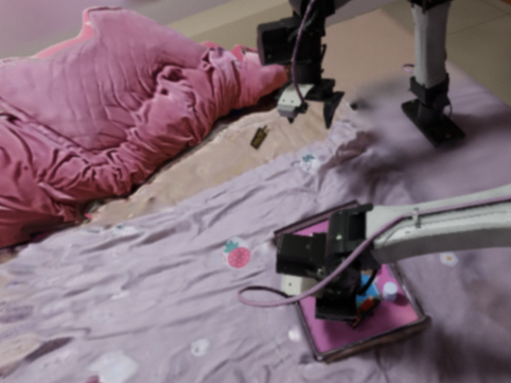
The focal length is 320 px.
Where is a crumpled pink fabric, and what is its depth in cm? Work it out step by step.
Pixel: (23, 162)
Opposite edges: (32, 55), (128, 191)
Size in the image = √((128 - 32)² + (191 - 55)²) = 166 px
True size ≈ 50.3 cm
Distance = focal length · true size / size in the image = 320 · 50.3 / 166 = 97.0 cm
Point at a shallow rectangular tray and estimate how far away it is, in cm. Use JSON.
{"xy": [422, 311], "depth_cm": 61.2}
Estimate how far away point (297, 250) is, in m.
0.459
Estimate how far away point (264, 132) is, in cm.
107.2
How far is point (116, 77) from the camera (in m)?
1.087
